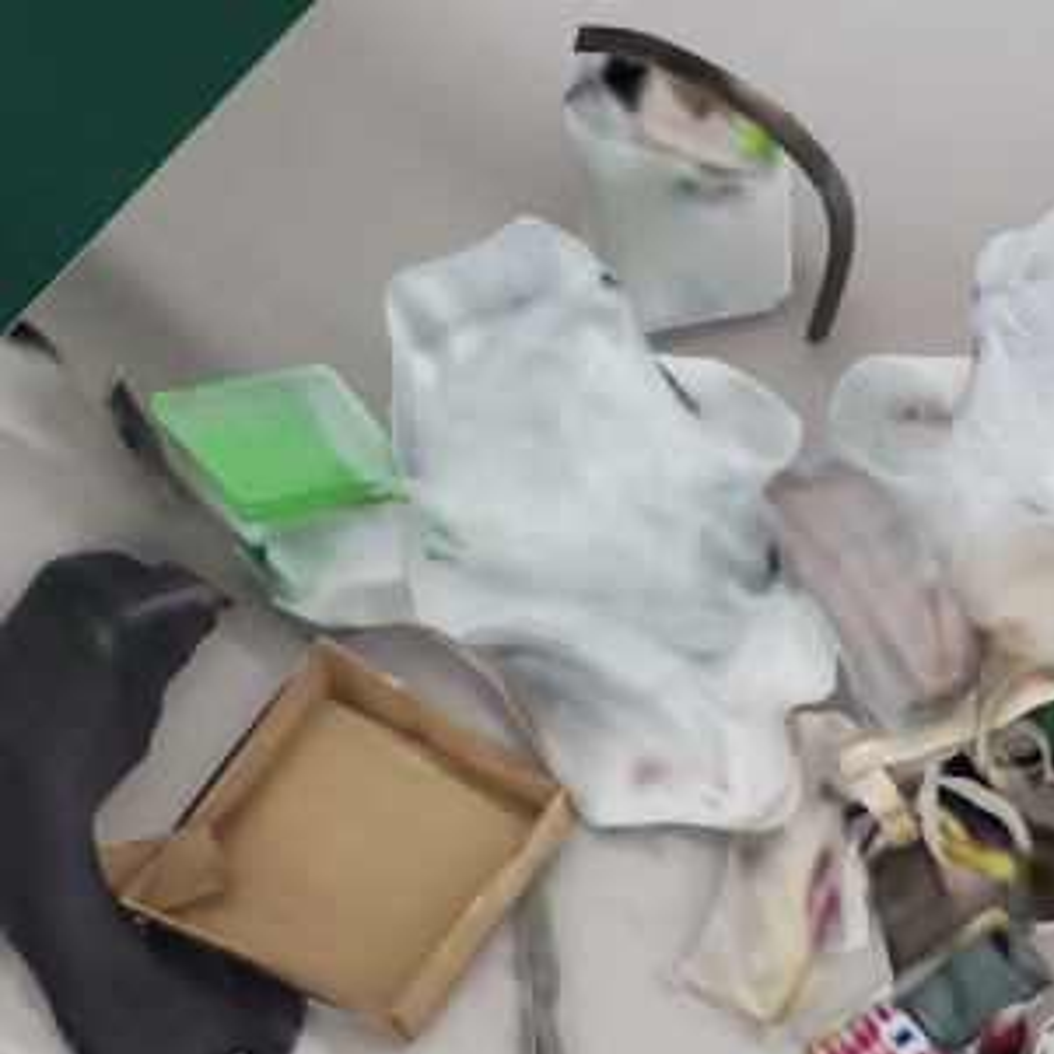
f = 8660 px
Q1. How distant is the large plastic bag at pixel column 565, row 488 from the green box at pixel column 267, row 442 (m)? Format: JSON
A1. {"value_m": 0.16}

Q2. How wide does the large plastic bag at pixel column 565, row 488 measure (m)? Format: JSON
A2. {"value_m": 0.24}

